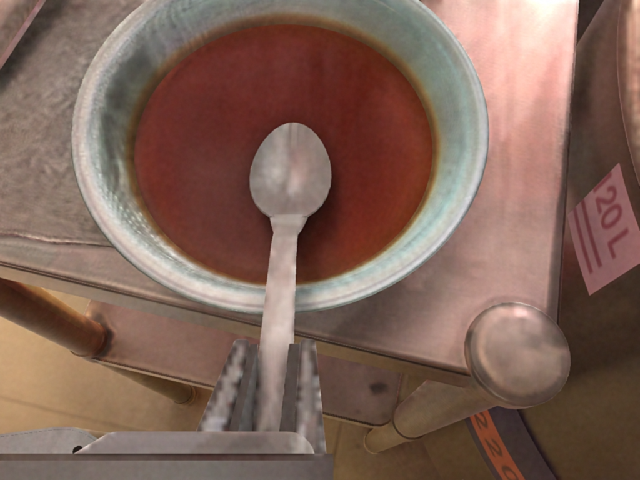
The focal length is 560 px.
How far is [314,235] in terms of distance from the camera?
0.243 m

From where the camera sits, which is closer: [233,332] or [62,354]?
[233,332]

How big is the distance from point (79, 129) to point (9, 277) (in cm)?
11.2

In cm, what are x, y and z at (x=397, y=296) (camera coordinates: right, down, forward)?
(3.7, 2.7, 26.7)

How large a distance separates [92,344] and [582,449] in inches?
18.08

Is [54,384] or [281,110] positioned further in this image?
[54,384]

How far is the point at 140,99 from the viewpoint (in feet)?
0.865

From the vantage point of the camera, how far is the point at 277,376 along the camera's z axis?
0.493ft

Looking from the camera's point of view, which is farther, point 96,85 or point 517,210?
point 517,210

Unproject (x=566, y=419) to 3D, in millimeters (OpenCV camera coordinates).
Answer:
(160, 116, 361)

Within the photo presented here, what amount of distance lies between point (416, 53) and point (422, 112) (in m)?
0.028

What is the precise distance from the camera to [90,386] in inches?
39.89

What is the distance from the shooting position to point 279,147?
251mm

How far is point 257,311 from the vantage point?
0.205 m

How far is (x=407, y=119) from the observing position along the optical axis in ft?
0.869

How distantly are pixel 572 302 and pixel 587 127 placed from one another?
0.318ft

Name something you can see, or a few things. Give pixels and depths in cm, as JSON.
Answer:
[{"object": "spoon", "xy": [275, 177], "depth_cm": 24.2}]

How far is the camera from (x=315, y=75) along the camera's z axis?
0.899ft
